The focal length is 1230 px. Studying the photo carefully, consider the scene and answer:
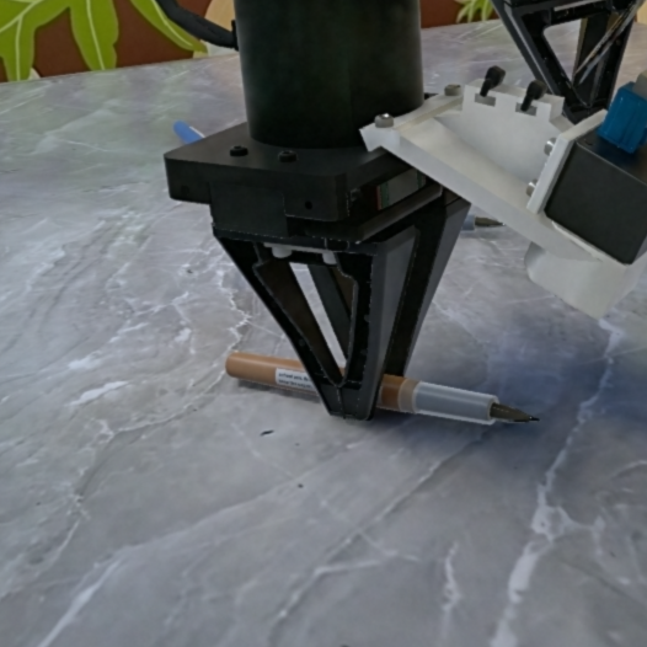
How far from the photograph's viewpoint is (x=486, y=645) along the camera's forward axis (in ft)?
1.006

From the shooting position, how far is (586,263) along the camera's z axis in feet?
1.158

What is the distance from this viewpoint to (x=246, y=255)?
1.368 feet

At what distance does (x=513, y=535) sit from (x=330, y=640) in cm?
6.8

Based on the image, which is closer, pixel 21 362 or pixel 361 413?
pixel 361 413

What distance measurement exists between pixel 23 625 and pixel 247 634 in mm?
62

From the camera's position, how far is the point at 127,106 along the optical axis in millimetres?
945

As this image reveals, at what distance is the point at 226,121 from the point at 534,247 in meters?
0.539

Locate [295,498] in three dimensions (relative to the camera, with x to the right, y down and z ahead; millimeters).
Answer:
(-9, 55, 385)

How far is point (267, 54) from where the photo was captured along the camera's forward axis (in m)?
0.374

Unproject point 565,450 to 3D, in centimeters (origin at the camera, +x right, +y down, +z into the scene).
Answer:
(7.9, 4.2, 39.7)

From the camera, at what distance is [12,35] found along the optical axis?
1.106 metres

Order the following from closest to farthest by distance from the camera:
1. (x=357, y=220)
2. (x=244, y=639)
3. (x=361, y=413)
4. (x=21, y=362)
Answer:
(x=244, y=639), (x=357, y=220), (x=361, y=413), (x=21, y=362)

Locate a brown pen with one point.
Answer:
[487,411]

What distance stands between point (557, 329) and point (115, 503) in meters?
0.195

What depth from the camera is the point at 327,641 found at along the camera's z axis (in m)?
0.315

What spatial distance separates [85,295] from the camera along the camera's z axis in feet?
1.879
